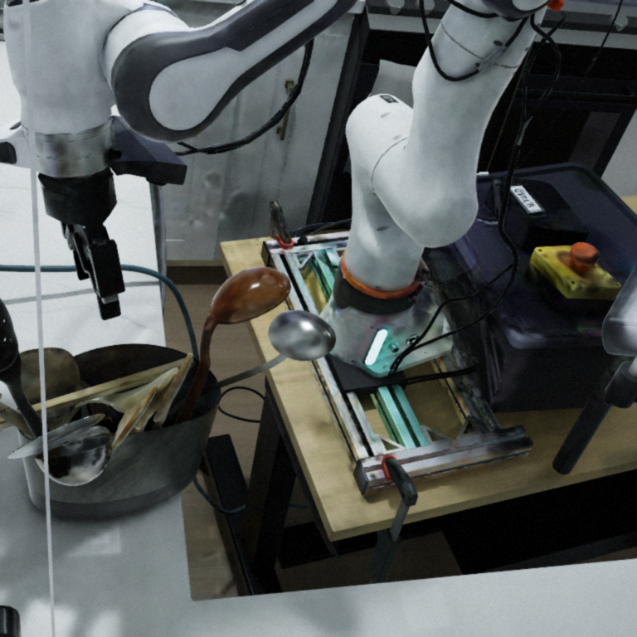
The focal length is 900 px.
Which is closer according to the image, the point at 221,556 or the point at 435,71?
the point at 435,71

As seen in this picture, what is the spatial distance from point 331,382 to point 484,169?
0.55 meters

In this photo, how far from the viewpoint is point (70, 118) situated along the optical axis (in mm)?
854

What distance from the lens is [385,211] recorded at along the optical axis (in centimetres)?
126.7

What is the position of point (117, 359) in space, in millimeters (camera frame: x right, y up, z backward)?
(-215, -44, -962)

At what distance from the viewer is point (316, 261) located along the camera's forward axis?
5.166 ft

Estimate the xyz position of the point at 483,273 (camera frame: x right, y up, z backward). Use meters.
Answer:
(0.251, 0.069, -1.372)

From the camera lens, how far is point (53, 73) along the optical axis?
2.702ft

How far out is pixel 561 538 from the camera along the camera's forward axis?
6.197 ft

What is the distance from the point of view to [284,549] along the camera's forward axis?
1.87 meters

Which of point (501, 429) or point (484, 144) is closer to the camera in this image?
point (501, 429)

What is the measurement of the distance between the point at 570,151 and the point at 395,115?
1.27 m

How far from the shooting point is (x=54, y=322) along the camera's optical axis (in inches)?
45.64

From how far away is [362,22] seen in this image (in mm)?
2003

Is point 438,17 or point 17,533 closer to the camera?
point 17,533

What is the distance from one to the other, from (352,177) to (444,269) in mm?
286

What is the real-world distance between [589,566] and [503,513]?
86.7 centimetres
